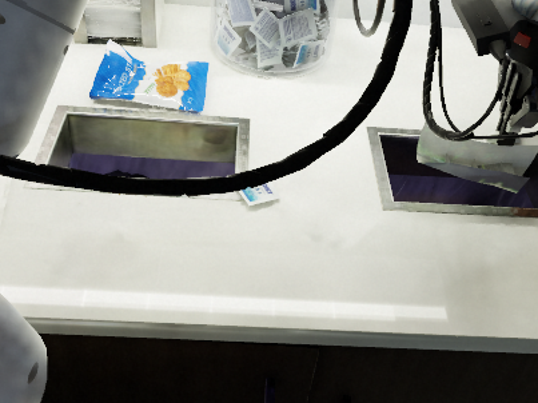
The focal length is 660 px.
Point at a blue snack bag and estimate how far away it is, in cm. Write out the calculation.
Position in the image: (107, 82)
Endpoints: (98, 69), (206, 82)
Apparent span = √((206 - 98)² + (82 - 69)²) = 109 px
Physical span ≈ 16.7 cm
Depth = focal length × physical span / apparent span = 660 × 16.7 / 109 = 101.1 cm
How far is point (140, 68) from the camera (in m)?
1.053
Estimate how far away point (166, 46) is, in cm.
115.1
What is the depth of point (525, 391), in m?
0.845
